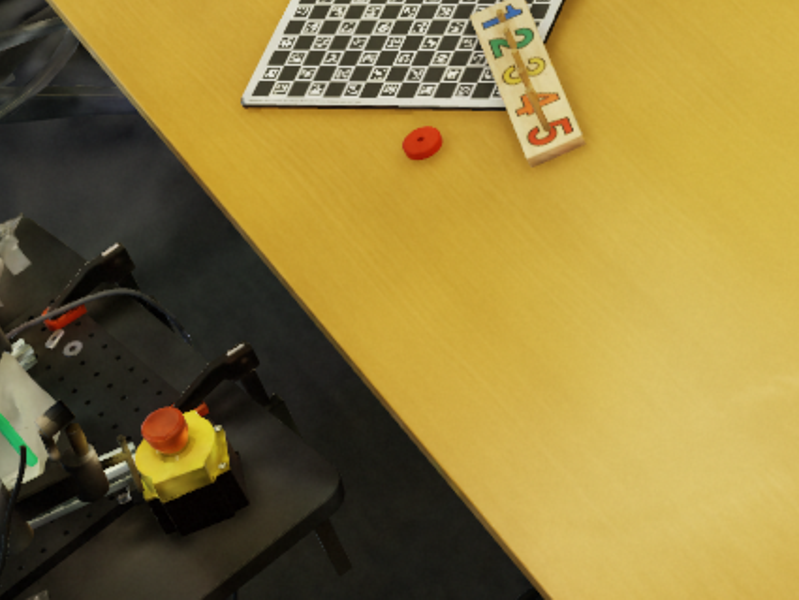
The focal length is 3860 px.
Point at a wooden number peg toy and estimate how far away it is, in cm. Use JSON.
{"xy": [516, 59], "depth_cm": 350.4}
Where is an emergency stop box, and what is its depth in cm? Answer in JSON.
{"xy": [196, 459], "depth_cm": 334.1}
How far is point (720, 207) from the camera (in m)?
3.321
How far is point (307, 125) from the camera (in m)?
3.610
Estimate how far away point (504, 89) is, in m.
3.515
